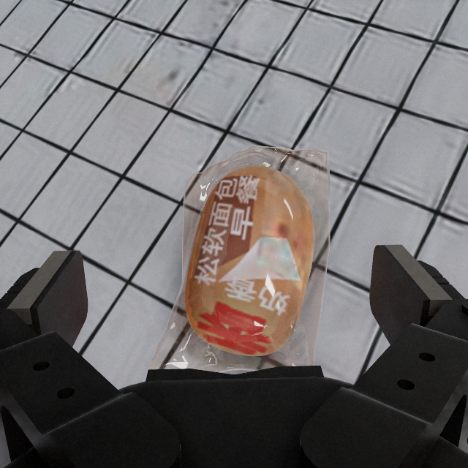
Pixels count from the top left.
alignment offset from the tool axis to the bread roll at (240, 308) - Right by 0.5 cm, down by 2.8 cm
the bread roll forward separation from the gripper tips along the approach axis - 2.6 cm
the spot at (249, 243) forward separation from the gripper tips along the approach axis - 4.2 cm
gap fingertips the spot at (246, 221) - 5.0 cm
sideways alignment to the spot at (249, 243) - Right by 0.9 cm
